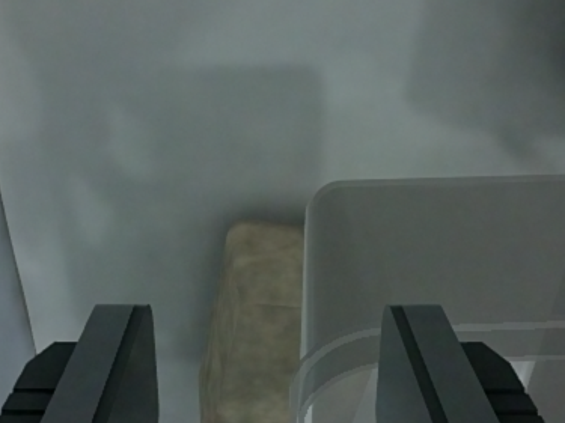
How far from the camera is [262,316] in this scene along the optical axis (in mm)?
277

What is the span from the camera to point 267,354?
288mm

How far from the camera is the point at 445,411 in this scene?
0.075 m

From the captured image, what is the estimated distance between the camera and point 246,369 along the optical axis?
0.959 feet

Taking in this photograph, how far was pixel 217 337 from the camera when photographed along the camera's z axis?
1.002 feet

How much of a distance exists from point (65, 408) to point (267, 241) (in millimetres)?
227

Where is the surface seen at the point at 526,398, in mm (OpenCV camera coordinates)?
(27, 21, 84)

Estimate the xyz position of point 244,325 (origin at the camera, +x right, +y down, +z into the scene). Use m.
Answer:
(-0.014, 0.043, 0.279)

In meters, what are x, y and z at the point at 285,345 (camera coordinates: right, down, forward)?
(0.001, 0.051, 0.286)

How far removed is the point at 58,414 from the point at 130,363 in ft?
0.040

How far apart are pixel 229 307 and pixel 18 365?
0.370 ft

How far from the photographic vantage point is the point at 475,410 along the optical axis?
7.5cm

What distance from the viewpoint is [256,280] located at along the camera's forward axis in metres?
0.281

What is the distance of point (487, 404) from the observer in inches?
3.00

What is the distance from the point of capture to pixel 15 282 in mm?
331
